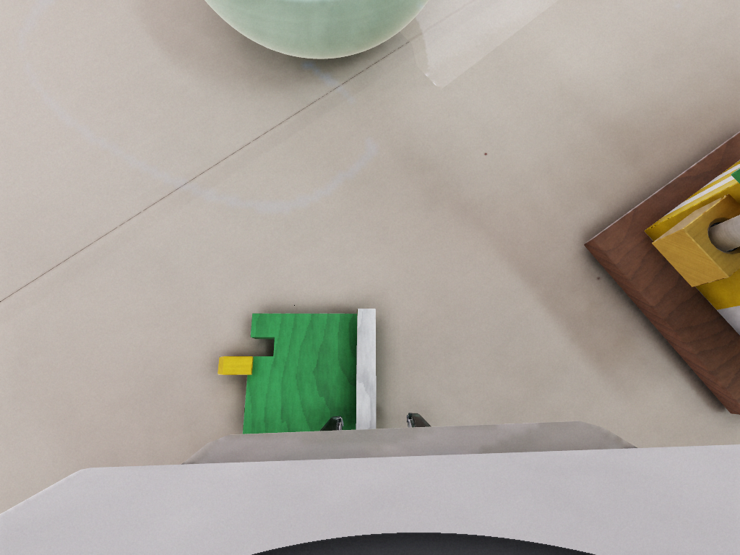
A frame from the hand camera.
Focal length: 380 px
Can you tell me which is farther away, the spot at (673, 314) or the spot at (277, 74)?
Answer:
The farther one is the spot at (277, 74).
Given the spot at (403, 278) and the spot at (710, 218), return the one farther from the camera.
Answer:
The spot at (403, 278) sits farther back.
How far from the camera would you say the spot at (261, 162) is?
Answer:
It's about 18.2 cm away.
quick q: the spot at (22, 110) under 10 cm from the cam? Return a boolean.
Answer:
False
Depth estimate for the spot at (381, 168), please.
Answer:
Somewhere near 18.2 cm.
